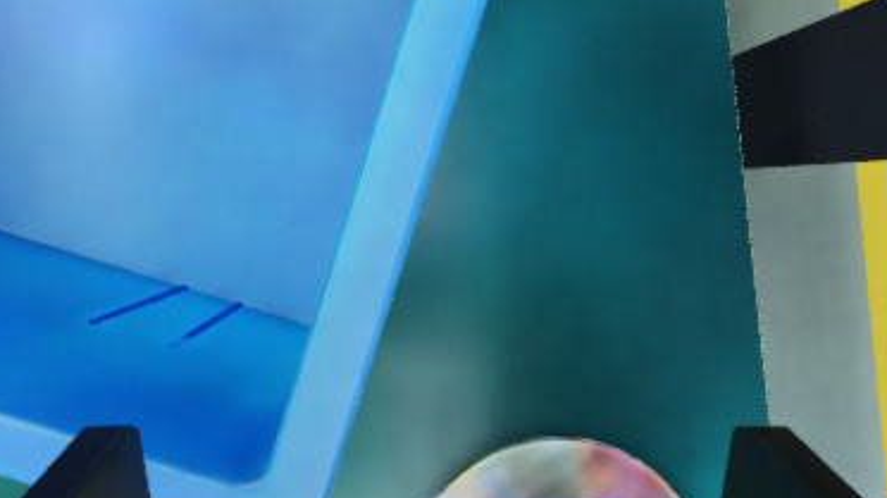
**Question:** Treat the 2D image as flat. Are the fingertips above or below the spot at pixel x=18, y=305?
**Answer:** below

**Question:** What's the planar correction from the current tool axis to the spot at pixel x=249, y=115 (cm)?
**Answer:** left 8.5 cm / up 3.1 cm

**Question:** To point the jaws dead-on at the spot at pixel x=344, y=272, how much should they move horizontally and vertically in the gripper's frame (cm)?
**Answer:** left 1.9 cm / up 1.3 cm

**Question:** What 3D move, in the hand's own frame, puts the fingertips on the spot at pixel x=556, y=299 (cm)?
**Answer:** right 7.5 cm / down 6.4 cm / forward 19.6 cm

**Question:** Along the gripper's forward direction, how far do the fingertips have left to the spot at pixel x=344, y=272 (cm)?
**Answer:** 3.8 cm

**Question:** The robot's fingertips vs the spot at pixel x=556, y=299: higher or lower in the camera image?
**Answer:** lower

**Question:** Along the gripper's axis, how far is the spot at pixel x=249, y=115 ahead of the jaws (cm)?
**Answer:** 20.9 cm

